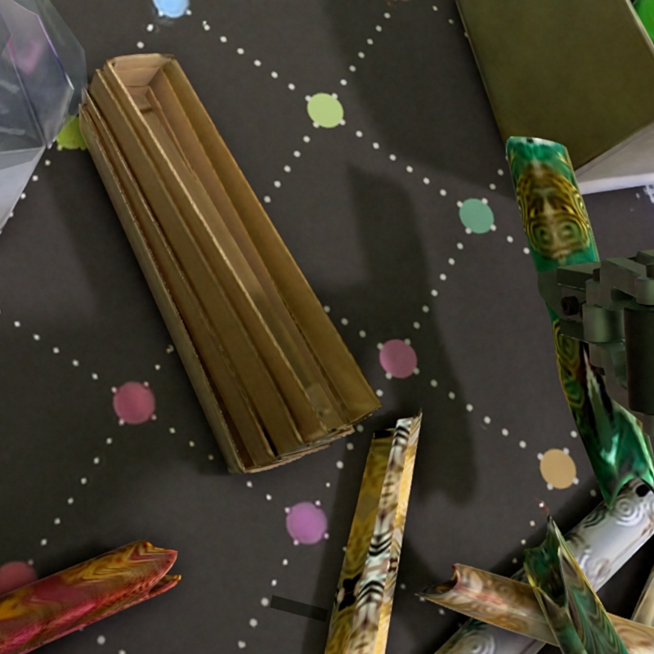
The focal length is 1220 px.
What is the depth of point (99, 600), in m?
0.35
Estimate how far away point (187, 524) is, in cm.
38.7
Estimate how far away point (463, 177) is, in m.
0.46
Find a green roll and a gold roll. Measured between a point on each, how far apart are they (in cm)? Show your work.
Green roll: pixel (584, 630), depth ≈ 35.7 cm
Gold roll: pixel (372, 582), depth ≈ 38.1 cm
Gap across the image ≈ 5.9 cm
Depth gap = 38.1 - 35.7 = 2.4 cm
Distance = √(gap across the image² + depth gap²) = √(5.9² + 2.4²) = 6.4 cm
